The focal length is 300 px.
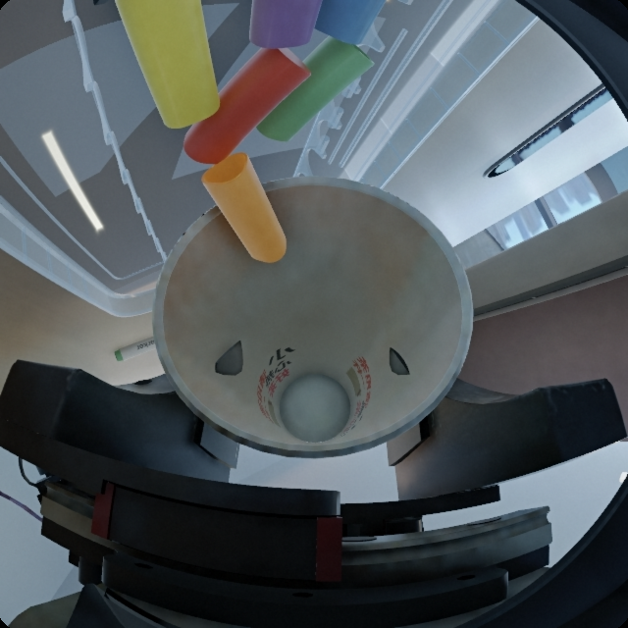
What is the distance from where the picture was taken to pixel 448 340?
6.9 centimetres

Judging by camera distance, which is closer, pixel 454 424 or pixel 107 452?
pixel 107 452

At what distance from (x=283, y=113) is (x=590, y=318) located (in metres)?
0.308

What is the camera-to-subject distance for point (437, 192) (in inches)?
9.06

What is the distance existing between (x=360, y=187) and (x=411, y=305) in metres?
0.042

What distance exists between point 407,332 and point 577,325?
252mm

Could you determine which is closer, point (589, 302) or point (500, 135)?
point (500, 135)

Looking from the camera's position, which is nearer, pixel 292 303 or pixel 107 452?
pixel 107 452

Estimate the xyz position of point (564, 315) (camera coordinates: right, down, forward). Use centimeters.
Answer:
(24.9, 0.1, 22.7)

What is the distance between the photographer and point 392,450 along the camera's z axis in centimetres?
11.4

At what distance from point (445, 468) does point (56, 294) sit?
6.35 inches

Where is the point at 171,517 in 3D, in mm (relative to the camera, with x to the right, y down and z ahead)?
(-17, 24, 27)

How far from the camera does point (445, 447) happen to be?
2.69 inches

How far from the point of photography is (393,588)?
0.97 inches

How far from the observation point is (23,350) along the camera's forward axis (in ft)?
0.401

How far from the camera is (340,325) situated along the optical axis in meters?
0.151

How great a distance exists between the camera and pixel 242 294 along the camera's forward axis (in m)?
0.112
